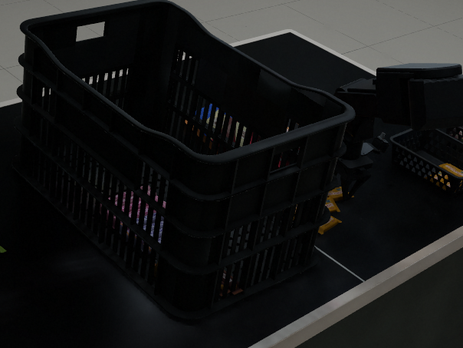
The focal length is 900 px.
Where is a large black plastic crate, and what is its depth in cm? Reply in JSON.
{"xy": [252, 176], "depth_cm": 146.1}
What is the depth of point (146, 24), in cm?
193.6
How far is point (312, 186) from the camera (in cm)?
159.3
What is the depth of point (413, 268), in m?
1.770
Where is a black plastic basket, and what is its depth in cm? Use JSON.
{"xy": [418, 160], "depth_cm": 202.1}
